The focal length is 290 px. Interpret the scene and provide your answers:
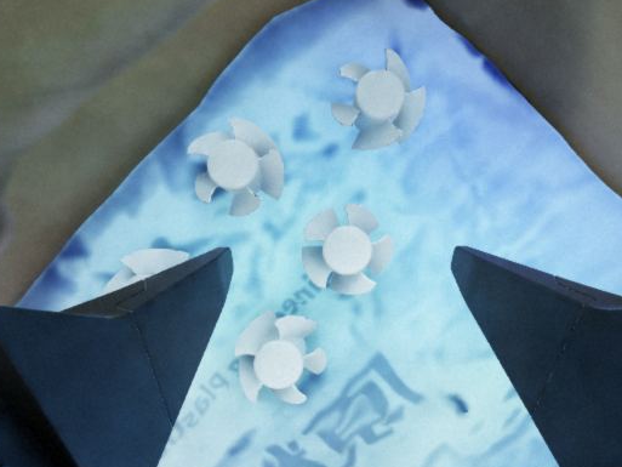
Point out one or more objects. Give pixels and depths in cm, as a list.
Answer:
- white plastic impeller [354,255]: 13.3 cm

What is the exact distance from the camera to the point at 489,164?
0.17 metres

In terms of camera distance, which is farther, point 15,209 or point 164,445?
point 15,209

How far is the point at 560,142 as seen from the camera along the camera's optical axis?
16.8 cm

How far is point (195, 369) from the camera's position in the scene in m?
0.09

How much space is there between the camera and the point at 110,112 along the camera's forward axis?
0.423ft

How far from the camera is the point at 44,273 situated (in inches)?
6.27

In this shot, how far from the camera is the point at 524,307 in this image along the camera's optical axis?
73 millimetres

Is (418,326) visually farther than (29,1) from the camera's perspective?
Yes

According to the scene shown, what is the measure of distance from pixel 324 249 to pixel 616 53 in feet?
0.53

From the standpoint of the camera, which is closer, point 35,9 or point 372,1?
point 35,9

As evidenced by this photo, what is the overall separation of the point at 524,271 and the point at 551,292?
14mm

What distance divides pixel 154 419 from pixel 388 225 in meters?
0.13

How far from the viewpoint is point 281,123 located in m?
0.16

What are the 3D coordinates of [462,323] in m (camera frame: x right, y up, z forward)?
(0.088, -0.052, 0.157)

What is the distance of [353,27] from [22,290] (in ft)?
0.79

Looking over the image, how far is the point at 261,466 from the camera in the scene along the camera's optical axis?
0.16 meters

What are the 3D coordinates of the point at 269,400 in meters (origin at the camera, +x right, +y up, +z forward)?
(-0.022, -0.093, 0.157)
